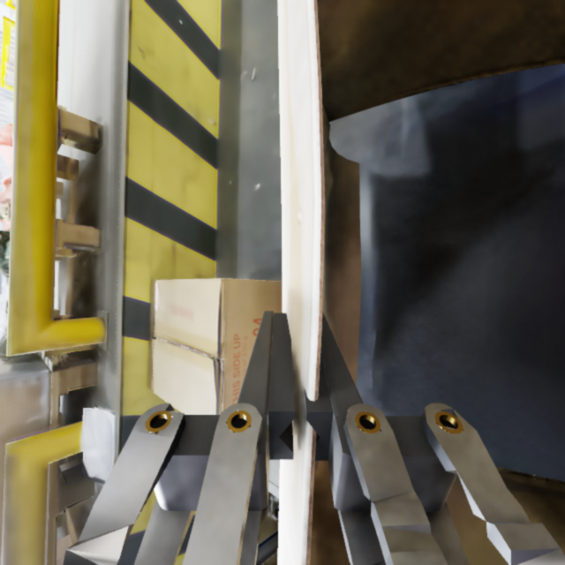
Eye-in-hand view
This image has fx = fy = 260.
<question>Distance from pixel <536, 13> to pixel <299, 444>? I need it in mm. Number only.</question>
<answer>400</answer>
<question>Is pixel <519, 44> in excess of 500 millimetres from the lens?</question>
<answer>Nope.</answer>
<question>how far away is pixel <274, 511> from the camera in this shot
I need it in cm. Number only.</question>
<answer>96.8</answer>
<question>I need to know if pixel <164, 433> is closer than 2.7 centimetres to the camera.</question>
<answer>Nope.</answer>
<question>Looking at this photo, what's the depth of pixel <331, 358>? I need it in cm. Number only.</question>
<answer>9.1</answer>
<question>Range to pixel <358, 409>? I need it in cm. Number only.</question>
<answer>6.7</answer>
